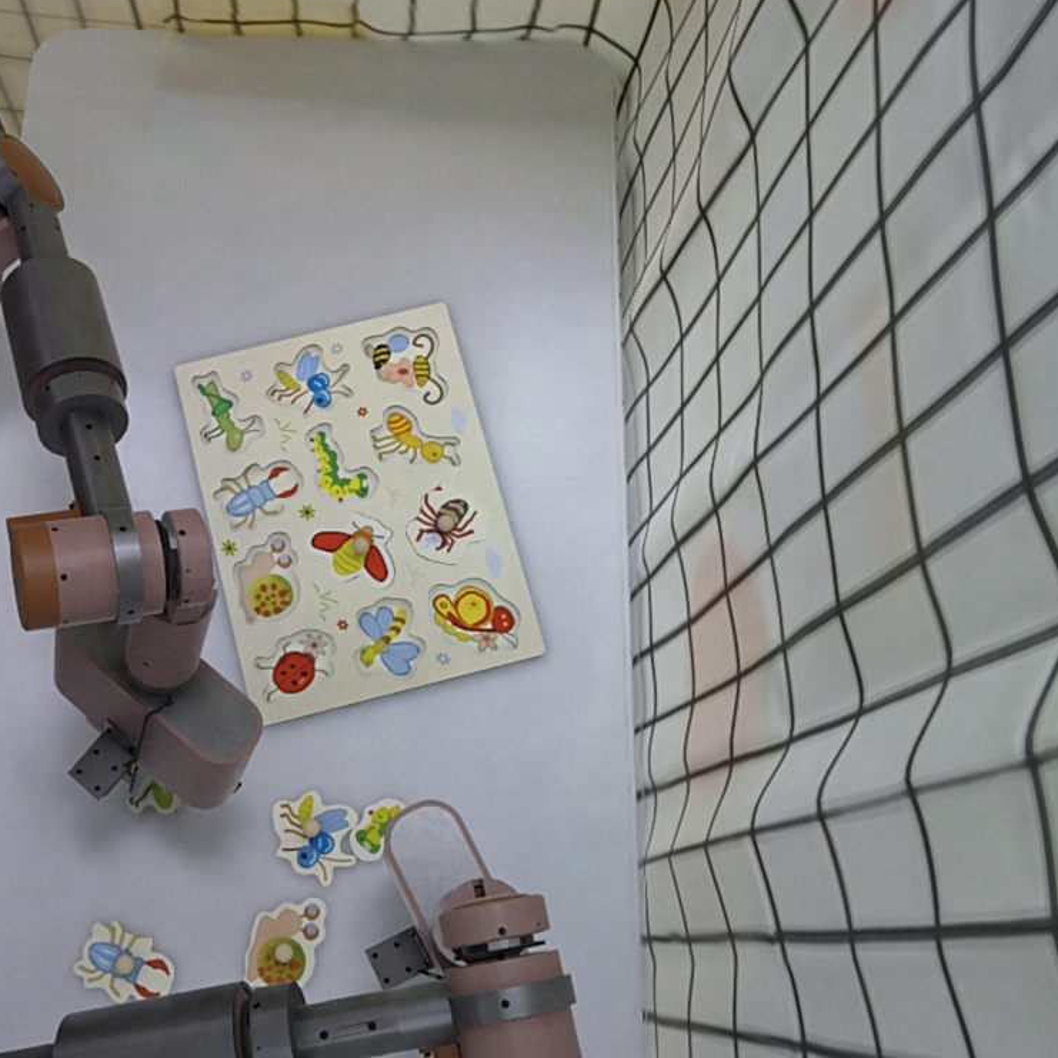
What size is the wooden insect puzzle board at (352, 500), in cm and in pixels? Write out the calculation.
Actual size ≈ 29.8 cm
Endpoints: (310, 334), (401, 692)
Apparent size = sqrt((401 - 310)^2 + (692 - 334)^2) = 369 px
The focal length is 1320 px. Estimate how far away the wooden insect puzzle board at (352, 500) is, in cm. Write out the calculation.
Distance from the camera = focal length * actual size / apparent size = 1320 * 29.8 / 369 = 106.6 cm
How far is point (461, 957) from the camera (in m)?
0.605
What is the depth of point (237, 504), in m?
1.025
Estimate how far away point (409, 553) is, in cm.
100.7
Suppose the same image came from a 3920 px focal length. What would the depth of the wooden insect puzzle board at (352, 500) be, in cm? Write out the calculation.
Distance from the camera = focal length * actual size / apparent size = 3920 * 29.8 / 369 = 316.6 cm
